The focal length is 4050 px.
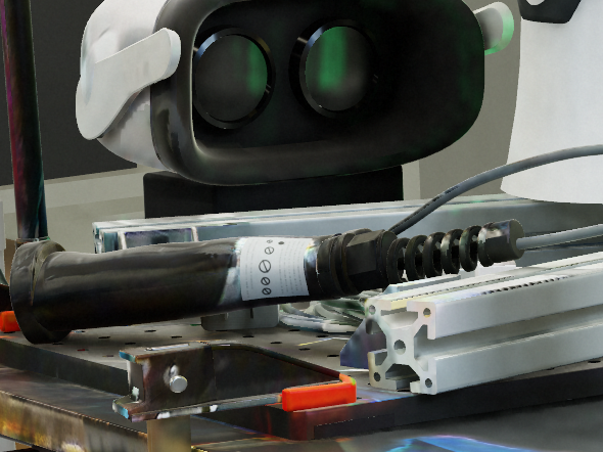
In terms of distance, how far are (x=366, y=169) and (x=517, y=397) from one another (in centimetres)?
34.6

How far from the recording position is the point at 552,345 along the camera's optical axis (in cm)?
178.9

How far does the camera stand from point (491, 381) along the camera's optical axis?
1764mm

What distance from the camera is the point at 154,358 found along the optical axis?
5.560 feet

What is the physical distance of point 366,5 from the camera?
2.113 meters

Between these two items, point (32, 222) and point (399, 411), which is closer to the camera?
point (399, 411)

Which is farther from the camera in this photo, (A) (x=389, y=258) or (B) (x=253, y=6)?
(B) (x=253, y=6)

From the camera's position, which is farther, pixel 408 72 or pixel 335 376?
pixel 408 72

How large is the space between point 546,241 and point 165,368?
0.702ft

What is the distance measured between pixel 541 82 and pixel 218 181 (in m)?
0.191

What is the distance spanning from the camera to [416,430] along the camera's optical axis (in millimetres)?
1743

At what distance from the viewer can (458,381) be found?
5.738 feet

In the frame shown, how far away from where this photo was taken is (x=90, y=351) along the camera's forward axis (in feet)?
6.232

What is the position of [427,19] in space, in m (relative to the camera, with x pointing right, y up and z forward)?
(0.065, 0.107, 2.100)

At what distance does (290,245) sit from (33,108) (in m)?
0.323

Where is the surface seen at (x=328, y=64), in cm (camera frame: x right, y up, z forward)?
(1.4, 8.3, 209.8)

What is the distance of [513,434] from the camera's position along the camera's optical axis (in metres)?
1.725
